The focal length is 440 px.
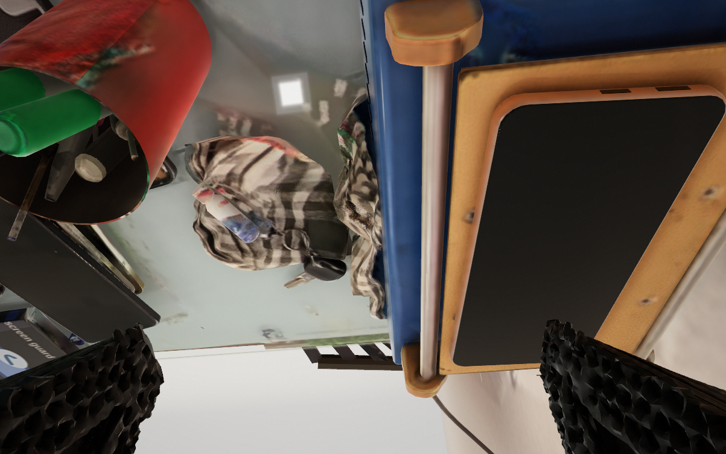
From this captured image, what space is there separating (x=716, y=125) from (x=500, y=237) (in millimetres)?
78

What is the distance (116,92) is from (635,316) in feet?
0.85

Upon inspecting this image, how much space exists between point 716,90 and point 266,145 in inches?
8.52

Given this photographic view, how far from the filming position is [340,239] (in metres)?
0.32

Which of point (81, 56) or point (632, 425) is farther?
point (81, 56)

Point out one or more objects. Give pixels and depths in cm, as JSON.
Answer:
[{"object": "green marker", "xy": [38, 121], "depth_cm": 12.1}, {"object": "smartphone", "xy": [606, 169], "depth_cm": 15.7}]

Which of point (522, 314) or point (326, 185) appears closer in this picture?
point (522, 314)

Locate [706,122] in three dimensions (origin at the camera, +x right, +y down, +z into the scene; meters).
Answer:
(0.111, -0.034, 0.145)

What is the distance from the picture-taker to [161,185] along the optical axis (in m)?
0.30

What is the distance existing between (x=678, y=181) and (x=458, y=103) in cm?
8.7

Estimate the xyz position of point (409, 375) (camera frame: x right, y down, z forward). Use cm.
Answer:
(2.9, 9.3, 27.8)

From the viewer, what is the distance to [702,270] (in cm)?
21.0

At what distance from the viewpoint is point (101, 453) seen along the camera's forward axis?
0.270 ft

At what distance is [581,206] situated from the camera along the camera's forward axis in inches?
6.63

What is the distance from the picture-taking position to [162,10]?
199 mm

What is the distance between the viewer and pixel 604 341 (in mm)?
250

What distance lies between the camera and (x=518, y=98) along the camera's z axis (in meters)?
0.14

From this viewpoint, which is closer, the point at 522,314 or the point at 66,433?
the point at 66,433
